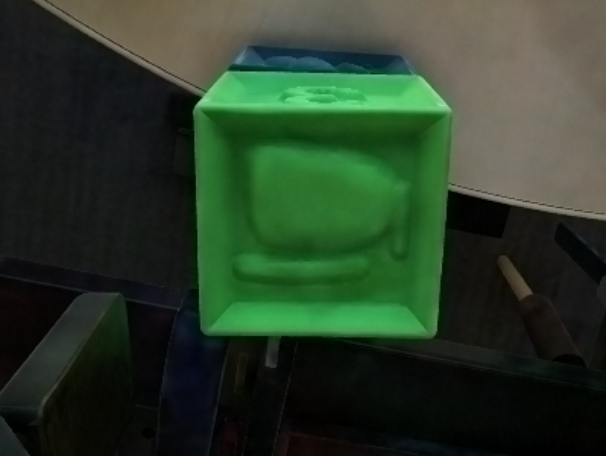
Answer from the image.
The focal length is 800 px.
<question>Which of the surface at (119, 297) and the green block seen at (330, 224) is at the greater distance from the camera?
Options: the surface at (119, 297) | the green block seen at (330, 224)</question>
<answer>the green block seen at (330, 224)</answer>
<question>depth from camera for the surface at (313, 186)
Options: 10.6 cm | 17.4 cm | 6.5 cm</question>
<answer>17.4 cm</answer>
<question>is the surface at (277, 134) more distant from the lens than the surface at (404, 25)
Options: No | Yes</question>
<answer>No</answer>
<question>How far do you reckon the surface at (172, 361) is from the surface at (277, 134)?
Options: 14.6 cm | 9.9 cm</question>
<answer>14.6 cm</answer>
